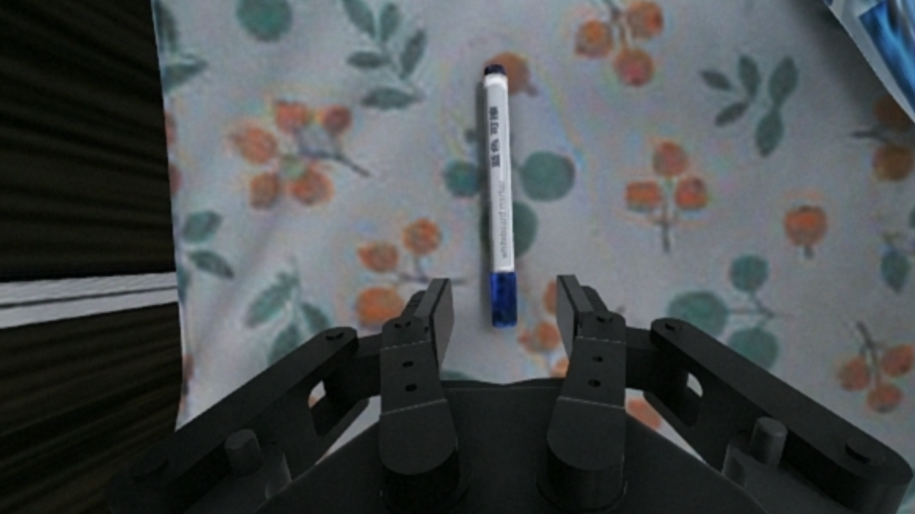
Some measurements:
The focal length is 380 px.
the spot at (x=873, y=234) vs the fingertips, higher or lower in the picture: higher
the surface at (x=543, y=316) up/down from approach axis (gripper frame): down by 4.1 cm
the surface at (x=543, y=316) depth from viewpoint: 23.5 cm
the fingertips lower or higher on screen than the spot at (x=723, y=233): lower
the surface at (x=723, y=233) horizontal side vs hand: right
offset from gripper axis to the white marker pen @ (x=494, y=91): left by 0.5 cm; up by 8.6 cm
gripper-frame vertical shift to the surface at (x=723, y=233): up by 0.8 cm
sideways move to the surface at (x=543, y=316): right by 2.4 cm
